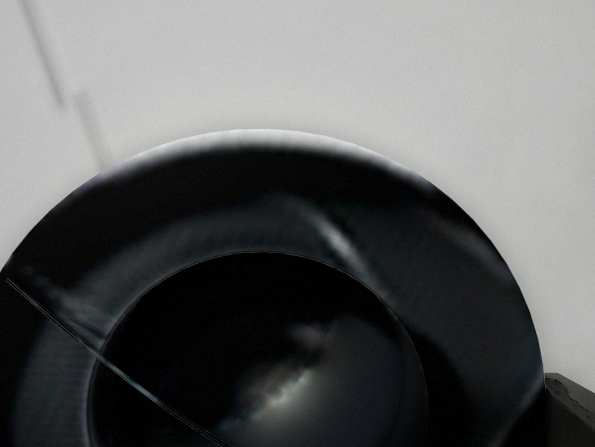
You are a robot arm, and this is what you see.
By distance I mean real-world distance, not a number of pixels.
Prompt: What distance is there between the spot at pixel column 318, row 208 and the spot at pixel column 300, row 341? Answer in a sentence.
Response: The direct distance between the spot at pixel column 318, row 208 and the spot at pixel column 300, row 341 works out to 27mm.

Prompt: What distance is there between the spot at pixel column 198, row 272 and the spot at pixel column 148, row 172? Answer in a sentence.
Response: The direct distance between the spot at pixel column 198, row 272 and the spot at pixel column 148, row 172 works out to 23mm.

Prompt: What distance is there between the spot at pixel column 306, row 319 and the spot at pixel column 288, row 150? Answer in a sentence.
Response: The direct distance between the spot at pixel column 306, row 319 and the spot at pixel column 288, row 150 works out to 30mm.

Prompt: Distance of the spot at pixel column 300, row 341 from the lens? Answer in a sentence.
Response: The distance from the camera to the spot at pixel column 300, row 341 comes out to 104mm.

